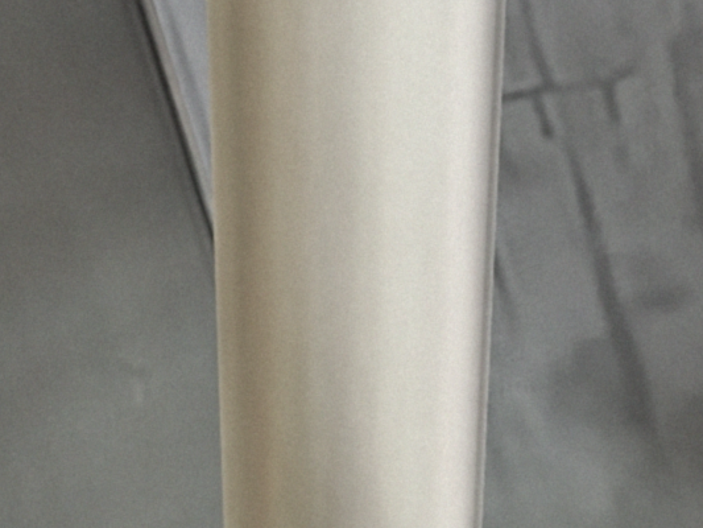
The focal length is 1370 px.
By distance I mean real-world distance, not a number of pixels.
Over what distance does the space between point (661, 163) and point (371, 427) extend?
0.28 m

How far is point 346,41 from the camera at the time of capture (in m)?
0.06

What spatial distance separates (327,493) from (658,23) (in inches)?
10.89

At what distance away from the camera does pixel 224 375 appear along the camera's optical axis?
76 mm

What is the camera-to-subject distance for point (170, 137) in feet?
1.33

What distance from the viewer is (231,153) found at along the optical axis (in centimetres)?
7.0

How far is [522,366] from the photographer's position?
14.78 inches

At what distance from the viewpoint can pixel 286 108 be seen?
66mm

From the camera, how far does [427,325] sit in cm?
7.1

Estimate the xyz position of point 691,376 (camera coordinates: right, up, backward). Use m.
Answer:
(0.087, -0.029, -0.352)

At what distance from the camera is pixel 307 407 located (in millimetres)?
72

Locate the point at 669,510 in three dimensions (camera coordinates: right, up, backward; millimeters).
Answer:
(85, -66, -367)

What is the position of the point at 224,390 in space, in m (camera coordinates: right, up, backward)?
(-0.007, -0.007, -0.076)

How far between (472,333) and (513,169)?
0.29m

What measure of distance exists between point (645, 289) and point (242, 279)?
0.29 meters

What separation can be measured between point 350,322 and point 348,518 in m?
0.01

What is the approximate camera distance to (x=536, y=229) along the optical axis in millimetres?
361
